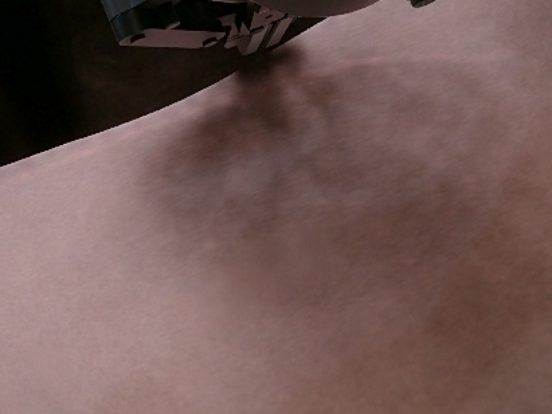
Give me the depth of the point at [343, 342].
58.3 centimetres
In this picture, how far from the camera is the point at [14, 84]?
67.5 centimetres
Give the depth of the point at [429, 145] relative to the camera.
62.2 centimetres
